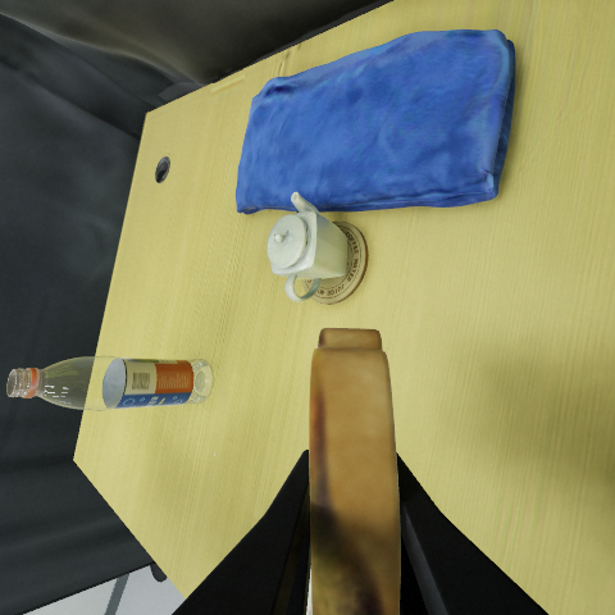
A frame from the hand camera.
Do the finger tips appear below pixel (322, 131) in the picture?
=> Yes.
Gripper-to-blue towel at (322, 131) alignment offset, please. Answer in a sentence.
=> You'd go 2.3 centimeters left and 10.5 centimeters up.
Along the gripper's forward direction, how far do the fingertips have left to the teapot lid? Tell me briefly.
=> Something like 27.0 centimeters.
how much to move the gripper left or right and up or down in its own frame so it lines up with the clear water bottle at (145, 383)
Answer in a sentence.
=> Shift 23.9 centimeters left and 17.4 centimeters down.
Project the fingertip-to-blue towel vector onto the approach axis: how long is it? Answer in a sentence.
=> That'd be 37.5 centimeters.
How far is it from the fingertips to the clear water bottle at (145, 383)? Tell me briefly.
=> Around 41.3 centimeters to the clear water bottle.
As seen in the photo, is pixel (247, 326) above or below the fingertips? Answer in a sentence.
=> Pixel (247, 326) appears above the fingertips in the photo.
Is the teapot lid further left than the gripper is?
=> yes
